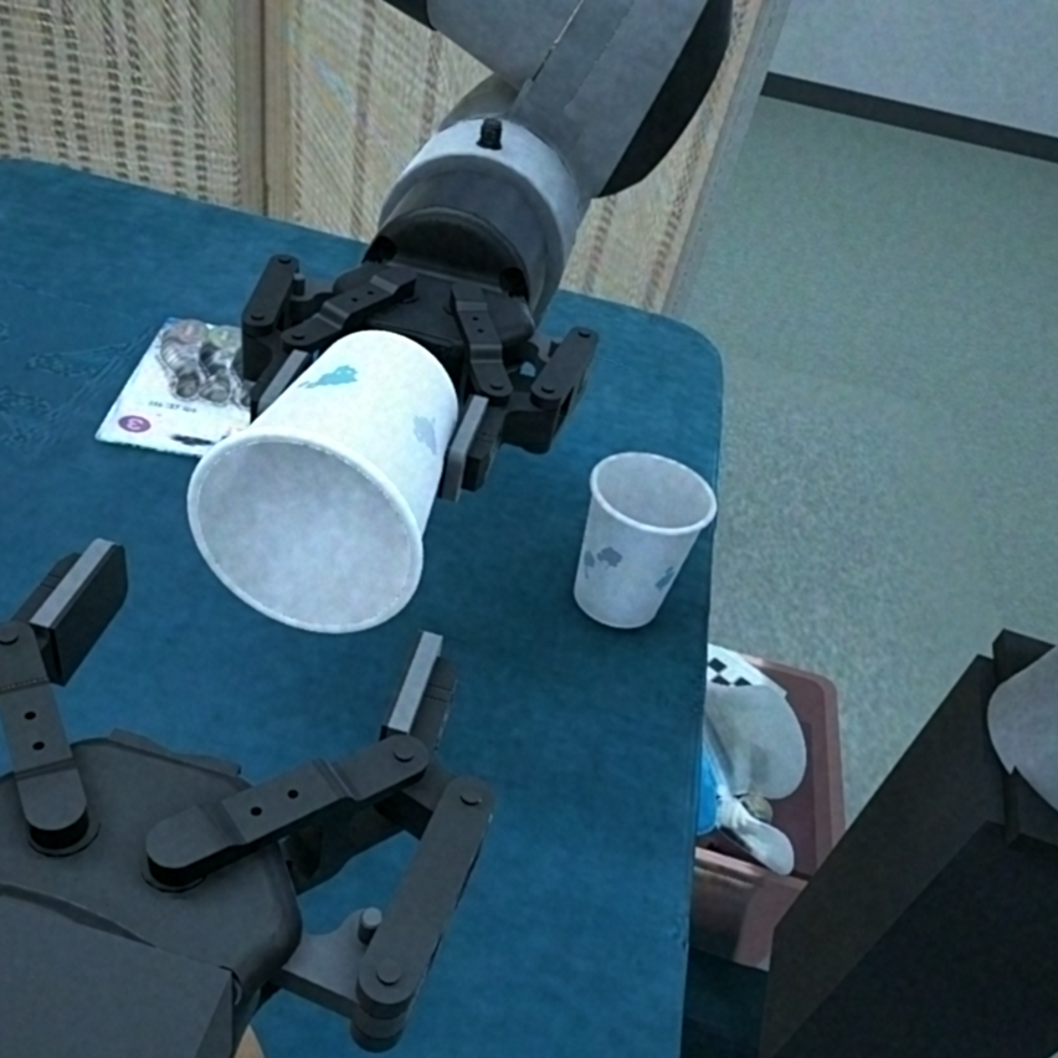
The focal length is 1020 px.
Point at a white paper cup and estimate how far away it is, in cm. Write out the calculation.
Position in the image: (350, 551)
Edges: (232, 592), (456, 400)
Size in the image = sqrt((456 - 232)**2 + (592 - 400)**2) = 295 px
True size ~ 10.0 cm
Distance = focal length * true size / size in the image = 1020 * 10.0 / 295 = 34.6 cm
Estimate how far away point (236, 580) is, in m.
0.326
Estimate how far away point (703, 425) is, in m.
0.805
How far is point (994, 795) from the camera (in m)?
0.578
